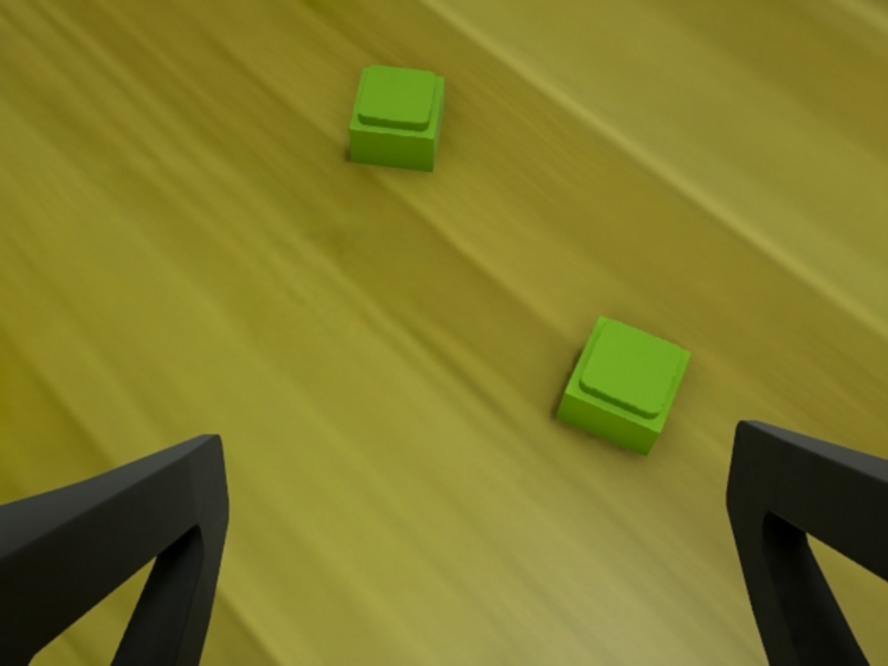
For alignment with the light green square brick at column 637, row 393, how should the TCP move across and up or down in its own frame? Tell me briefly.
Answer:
Go 5.5 cm right and 6.1 cm down.
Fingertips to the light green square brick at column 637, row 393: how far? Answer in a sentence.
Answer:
The light green square brick at column 637, row 393 is located 15.9 cm from the end effector's fingertips.
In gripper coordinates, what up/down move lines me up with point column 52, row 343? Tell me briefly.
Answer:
Move 5.9 cm down.
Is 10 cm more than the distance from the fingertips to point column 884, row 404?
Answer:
no
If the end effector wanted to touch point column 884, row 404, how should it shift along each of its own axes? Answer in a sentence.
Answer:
The gripper should go 14.4 cm right, 7.8 cm down and 15.9 cm forward.
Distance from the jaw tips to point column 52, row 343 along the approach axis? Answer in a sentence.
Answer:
Depth-wise, along the approach, point column 52, row 343 lies in front of the fingers by 16.9 cm.
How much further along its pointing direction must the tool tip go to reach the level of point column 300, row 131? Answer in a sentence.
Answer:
The axial distance from the jaws to point column 300, row 131 is 24.9 cm.
